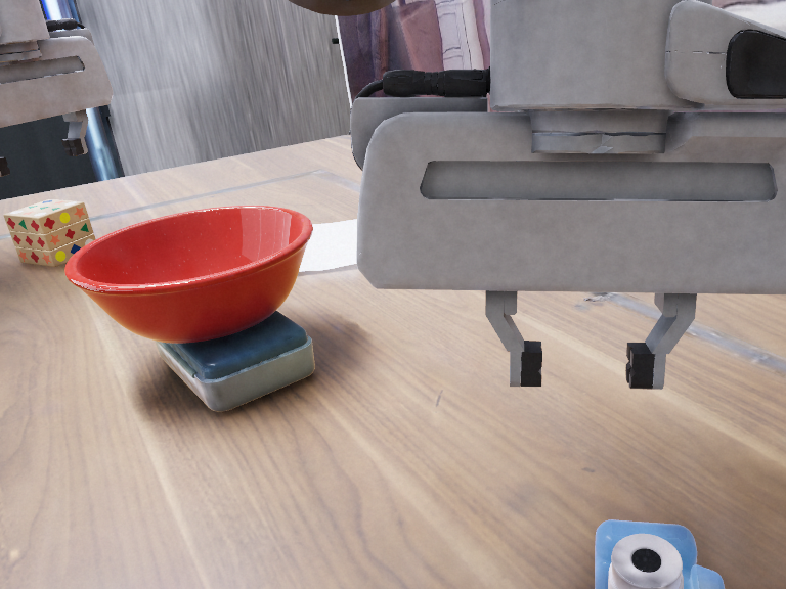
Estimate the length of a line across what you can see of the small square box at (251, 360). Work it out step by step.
Real size ~ 9.6 cm
Opposite edges: (181, 378), (313, 345)
Size in the image = sqrt((313 - 181)**2 + (378 - 345)**2) = 136 px
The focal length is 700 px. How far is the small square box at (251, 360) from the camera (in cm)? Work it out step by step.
Depth = focal length * real size / size in the image = 700 * 9.6 / 136 = 49.4 cm
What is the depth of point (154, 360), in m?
0.542
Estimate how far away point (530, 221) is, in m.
0.289
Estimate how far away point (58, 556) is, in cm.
35.6
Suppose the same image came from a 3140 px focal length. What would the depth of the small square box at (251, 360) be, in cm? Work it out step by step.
Depth = focal length * real size / size in the image = 3140 * 9.6 / 136 = 221.6 cm
